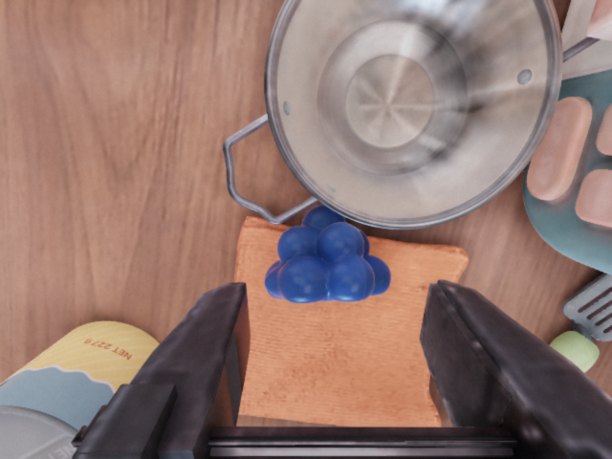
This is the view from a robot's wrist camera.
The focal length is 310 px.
As far as I can tell, the silver pot at pixel column 410, row 121 is 13.1 cm from the camera.
The range from the camera to point column 320, row 311 is 14.5 cm.
Looking at point column 586, row 126 and point column 355, row 330, the one further back is point column 355, row 330.
From the viewpoint of this photo, point column 456, row 429 is 5.5 cm away.
The blue fruit at pixel column 314, row 256 is at a depth of 10.5 cm.
The estimated depth of point column 412, row 285 from the camera is 14.2 cm.
Point column 332, row 216 is at a depth of 11.3 cm.
The depth of point column 451, row 132 is 12.9 cm.
